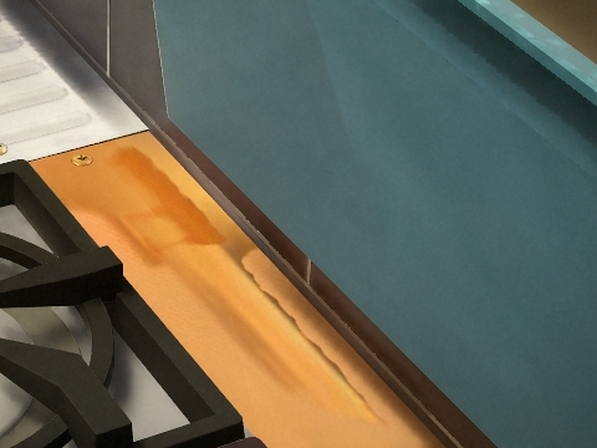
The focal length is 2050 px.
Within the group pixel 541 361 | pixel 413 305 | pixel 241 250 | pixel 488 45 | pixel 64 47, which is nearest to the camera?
pixel 488 45

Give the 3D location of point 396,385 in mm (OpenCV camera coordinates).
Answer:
(27, 44, 562)

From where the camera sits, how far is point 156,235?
62.0 centimetres

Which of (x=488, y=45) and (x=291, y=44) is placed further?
(x=291, y=44)

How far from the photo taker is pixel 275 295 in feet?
1.96

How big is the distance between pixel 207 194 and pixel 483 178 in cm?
21.9

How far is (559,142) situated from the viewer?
1.308ft

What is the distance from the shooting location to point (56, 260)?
1.798 ft

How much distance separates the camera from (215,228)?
62.5cm

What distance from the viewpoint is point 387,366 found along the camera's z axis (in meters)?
0.56

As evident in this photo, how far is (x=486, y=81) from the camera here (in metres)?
0.41

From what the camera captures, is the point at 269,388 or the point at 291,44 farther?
the point at 269,388

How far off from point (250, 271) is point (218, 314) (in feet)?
0.08

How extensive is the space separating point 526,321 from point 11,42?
0.32 m

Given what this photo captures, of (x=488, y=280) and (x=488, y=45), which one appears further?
(x=488, y=280)

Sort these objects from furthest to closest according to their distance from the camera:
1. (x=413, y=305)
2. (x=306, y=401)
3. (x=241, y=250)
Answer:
(x=241, y=250) > (x=306, y=401) > (x=413, y=305)

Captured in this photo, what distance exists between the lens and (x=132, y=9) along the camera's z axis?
656 millimetres

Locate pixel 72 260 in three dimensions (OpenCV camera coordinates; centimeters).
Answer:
(-6.0, 1.0, 54.8)

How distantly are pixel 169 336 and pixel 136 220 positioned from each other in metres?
0.10

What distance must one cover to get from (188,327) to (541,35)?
21.7 cm

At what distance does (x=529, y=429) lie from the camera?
45.4 centimetres

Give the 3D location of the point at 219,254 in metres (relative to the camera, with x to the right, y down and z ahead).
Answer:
(-0.024, 0.009, 0.614)

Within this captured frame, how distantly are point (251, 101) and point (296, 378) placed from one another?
8.7 centimetres
